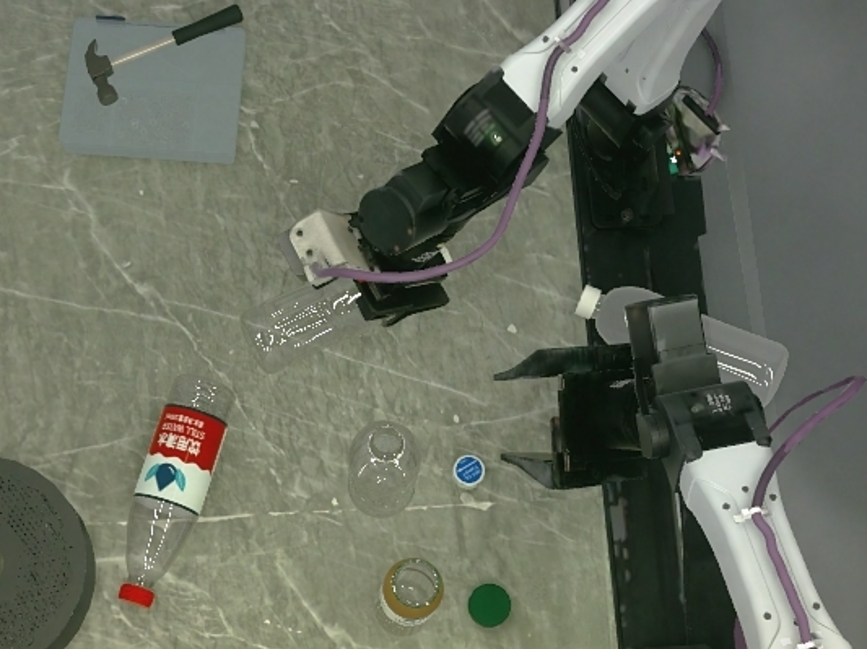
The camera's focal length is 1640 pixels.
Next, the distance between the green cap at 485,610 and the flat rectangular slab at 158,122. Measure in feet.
1.9 feet

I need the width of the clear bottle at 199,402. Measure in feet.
0.2 feet

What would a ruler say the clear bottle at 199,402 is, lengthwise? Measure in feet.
0.7 feet

